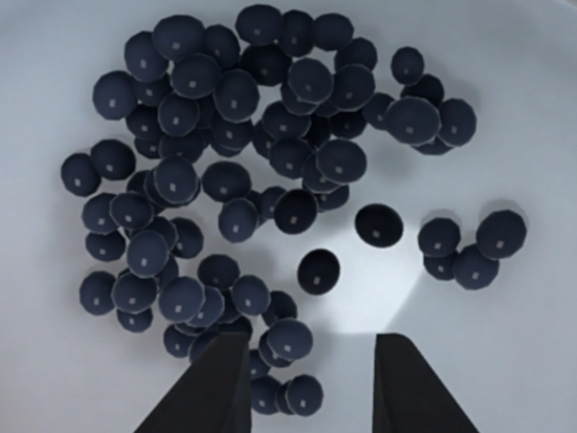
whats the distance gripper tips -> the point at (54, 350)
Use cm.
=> 6.7 cm
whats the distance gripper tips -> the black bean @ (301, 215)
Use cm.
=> 4.3 cm
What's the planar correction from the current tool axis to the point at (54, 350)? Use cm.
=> left: 3.8 cm and down: 3.3 cm
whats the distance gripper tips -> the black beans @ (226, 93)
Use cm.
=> 4.5 cm
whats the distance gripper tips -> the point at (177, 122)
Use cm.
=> 4.7 cm
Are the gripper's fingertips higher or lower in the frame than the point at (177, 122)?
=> lower
